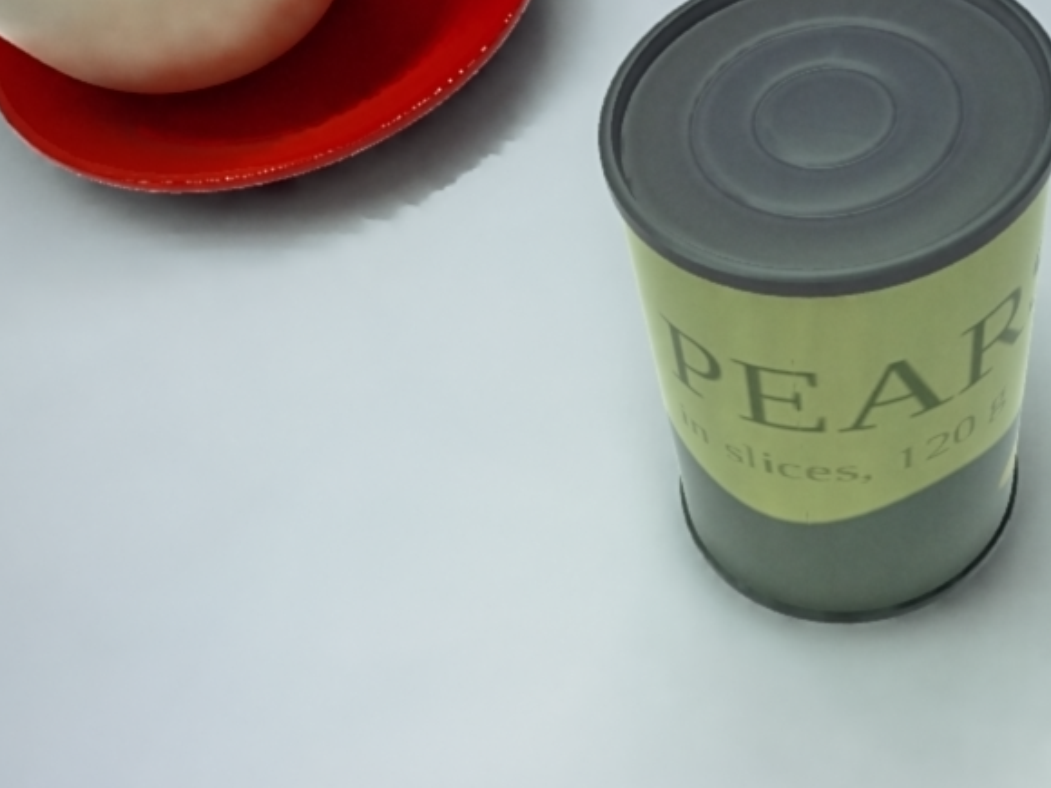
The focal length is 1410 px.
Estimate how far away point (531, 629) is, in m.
0.179
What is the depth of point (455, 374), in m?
0.202
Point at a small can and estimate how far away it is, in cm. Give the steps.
Position in the image: (816, 488)
Opposite edges: (630, 257), (1032, 312)
Size in pixels = sqrt((1032 - 630)^2 + (312 - 257)^2) = 406 px
True size: about 4.0 cm
Depth = focal length * true size / size in pixels = 1410 * 4.0 / 406 = 13.9 cm
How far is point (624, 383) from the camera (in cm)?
19.7
